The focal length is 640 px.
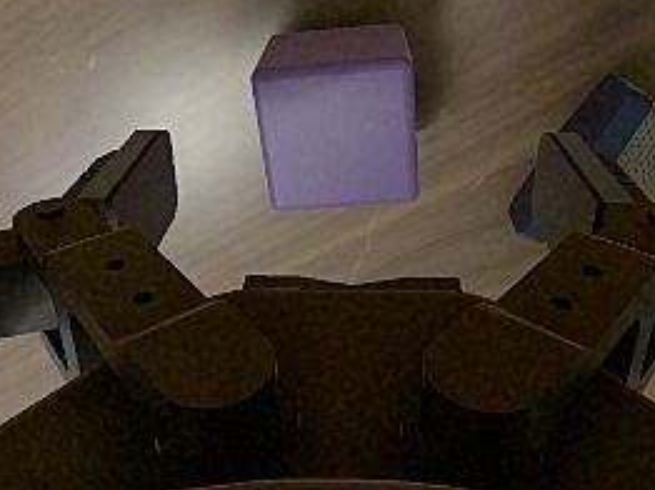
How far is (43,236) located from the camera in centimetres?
10.1

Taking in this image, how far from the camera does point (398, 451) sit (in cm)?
6.7

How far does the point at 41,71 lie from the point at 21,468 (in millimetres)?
168

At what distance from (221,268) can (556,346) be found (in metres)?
0.183

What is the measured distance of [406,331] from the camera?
0.082 m

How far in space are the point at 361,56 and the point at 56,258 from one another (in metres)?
0.099

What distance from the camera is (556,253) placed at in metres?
0.086

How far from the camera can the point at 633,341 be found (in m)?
0.088

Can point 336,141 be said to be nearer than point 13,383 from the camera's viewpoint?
Yes

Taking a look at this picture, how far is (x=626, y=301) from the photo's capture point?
7.7 cm

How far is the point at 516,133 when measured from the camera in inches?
8.09

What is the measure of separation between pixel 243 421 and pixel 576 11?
0.558 feet

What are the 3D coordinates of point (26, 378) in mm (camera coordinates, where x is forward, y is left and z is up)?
(273, 122, -52)

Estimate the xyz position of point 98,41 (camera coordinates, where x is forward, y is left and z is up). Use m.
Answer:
(0.195, 0.071, 0.064)

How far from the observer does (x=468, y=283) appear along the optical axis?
238 millimetres

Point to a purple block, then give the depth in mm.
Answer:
(311, 118), 162 mm
